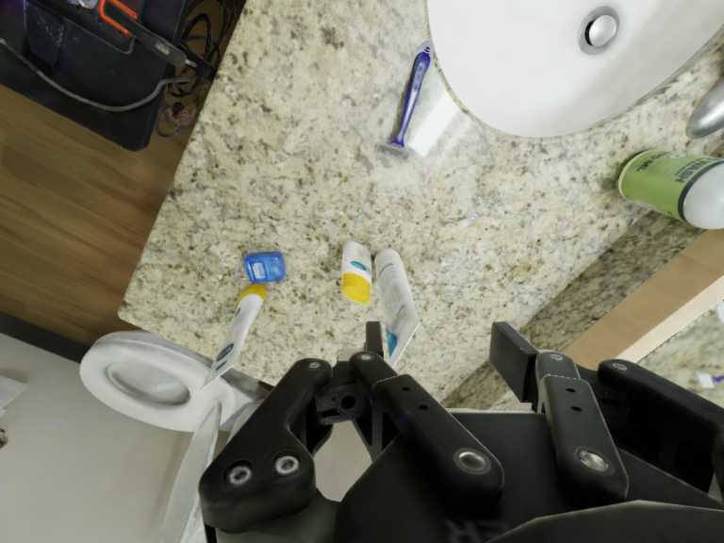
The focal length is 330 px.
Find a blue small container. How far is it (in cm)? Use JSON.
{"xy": [254, 266], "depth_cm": 45.7}
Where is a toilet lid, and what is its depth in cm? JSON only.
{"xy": [177, 520], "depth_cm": 89.6}
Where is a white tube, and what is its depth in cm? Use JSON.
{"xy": [221, 360], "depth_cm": 37.8}
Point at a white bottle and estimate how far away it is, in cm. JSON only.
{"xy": [352, 250], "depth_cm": 43.4}
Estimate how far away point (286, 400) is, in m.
0.096
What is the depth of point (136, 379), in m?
1.263
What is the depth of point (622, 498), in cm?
6.4
